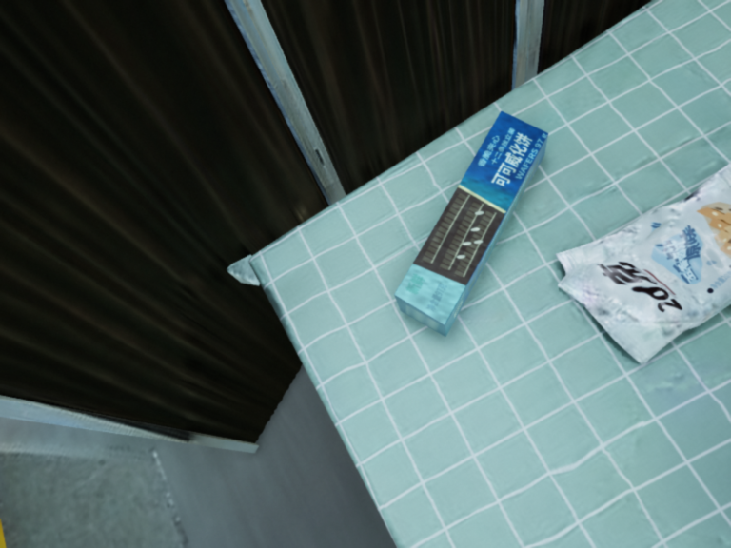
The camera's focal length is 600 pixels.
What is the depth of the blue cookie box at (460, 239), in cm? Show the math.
Actual size ≈ 20.7 cm
Edges: (417, 320), (525, 121)
Apparent size = sqrt((525 - 417)^2 + (320 - 121)^2) = 226 px
Distance = focal length * actual size / apparent size = 600 * 20.7 / 226 = 55.0 cm
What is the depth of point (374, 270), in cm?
56.5
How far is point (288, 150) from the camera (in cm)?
91.1
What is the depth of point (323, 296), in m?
0.565
